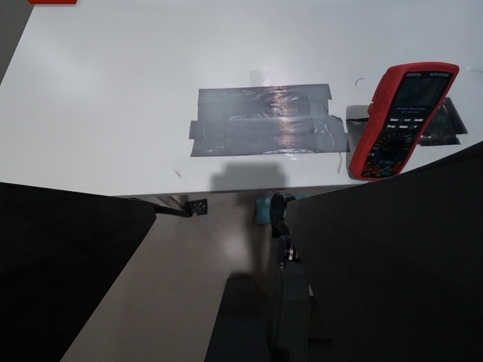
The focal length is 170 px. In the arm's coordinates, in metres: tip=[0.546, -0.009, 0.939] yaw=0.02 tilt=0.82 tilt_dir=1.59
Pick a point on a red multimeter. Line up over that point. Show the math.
Red multimeter: pixel (413, 84)
Going straight down, the gripper lands at: (239, 227)
Error right in the image: about 0.246 m
Error up in the image: about 0.176 m
Image right, in the arm's axes = (cos(yaw), sin(yaw)) = (cos(0.02), sin(0.02)) = (1.000, 0.020)
Image up, in the arm's axes = (-sin(yaw), cos(yaw)) = (-0.020, 1.000)
Move = error right * image right + error up * image up = 0.246 * (1.000, 0.020) + 0.176 * (-0.020, 1.000) = (0.242, 0.181) m
New position = tip + move = (0.546, -0.009) + (0.242, 0.181) = (0.788, 0.172) m
Length of the move = sqrt(0.242^2 + 0.181^2) = 0.302 m
Lined up to begin with (within 0.02 m)? 0.302 >= 0.02, so no
